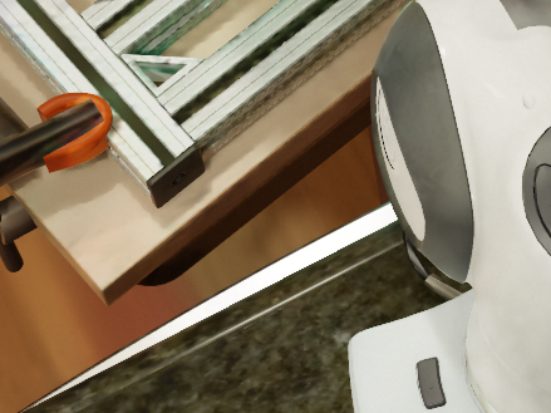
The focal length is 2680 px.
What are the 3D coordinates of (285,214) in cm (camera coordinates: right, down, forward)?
(0.9, 0.7, 242.6)

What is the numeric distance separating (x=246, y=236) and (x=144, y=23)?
81.1 cm

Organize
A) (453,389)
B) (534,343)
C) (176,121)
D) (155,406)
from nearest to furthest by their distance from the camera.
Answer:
(534,343), (453,389), (155,406), (176,121)

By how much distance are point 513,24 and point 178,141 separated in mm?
599

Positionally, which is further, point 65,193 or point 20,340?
point 20,340

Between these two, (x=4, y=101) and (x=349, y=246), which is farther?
(x=4, y=101)

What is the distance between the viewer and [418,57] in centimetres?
101.8

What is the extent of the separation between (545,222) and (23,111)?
753 millimetres

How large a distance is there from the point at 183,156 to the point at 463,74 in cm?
59.7

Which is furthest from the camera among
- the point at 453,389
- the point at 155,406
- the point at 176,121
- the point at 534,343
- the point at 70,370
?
the point at 70,370

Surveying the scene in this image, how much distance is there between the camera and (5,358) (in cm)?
239.9

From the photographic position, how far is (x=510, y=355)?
100.1 centimetres

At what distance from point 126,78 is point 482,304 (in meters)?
0.638

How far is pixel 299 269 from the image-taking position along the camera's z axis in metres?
1.483

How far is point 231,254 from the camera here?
7.927ft

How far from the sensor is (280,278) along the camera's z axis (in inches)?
58.34

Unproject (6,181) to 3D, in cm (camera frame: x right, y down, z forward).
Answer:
(-15.9, -1.5, 159.0)

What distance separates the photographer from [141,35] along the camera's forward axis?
162.1 cm

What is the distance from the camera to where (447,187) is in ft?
3.290

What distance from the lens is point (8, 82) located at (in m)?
1.658

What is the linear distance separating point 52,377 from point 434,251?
1.392 meters

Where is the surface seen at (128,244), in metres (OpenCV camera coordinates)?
(-0.088, 0.023, 1.612)

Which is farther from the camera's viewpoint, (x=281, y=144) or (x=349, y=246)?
(x=281, y=144)
